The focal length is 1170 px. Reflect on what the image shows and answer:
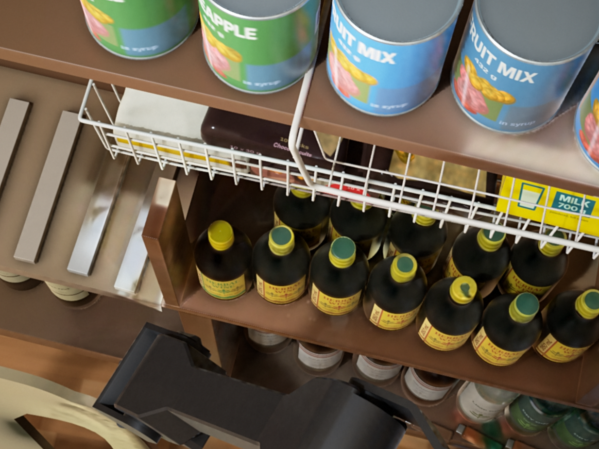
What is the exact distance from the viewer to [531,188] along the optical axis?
3.295 feet

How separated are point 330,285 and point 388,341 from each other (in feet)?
0.47

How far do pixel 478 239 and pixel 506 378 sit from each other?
20.5cm

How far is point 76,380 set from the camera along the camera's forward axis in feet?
6.44

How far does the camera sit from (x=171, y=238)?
1236 mm

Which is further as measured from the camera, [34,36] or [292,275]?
[292,275]

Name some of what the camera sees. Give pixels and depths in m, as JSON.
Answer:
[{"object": "herbal wine bottle", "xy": [274, 250], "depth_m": 1.273}, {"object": "tin can", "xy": [501, 91], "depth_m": 0.767}, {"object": "white wire basket", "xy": [367, 199], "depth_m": 0.929}]

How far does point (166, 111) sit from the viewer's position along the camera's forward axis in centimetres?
110.4

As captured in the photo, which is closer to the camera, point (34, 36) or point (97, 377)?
point (34, 36)

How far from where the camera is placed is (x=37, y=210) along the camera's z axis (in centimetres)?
143.5

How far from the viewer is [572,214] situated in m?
1.01

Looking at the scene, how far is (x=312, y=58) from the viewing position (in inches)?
32.53

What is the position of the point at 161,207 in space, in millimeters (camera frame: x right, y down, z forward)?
(-138, -17, 1169)

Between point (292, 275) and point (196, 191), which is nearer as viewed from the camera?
point (292, 275)

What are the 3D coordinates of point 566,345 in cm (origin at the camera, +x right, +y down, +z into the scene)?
(30.0, 13.6, 131.1)

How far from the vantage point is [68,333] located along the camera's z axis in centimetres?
191.8

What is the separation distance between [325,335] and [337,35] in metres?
0.70

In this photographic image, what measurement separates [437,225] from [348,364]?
64.3cm
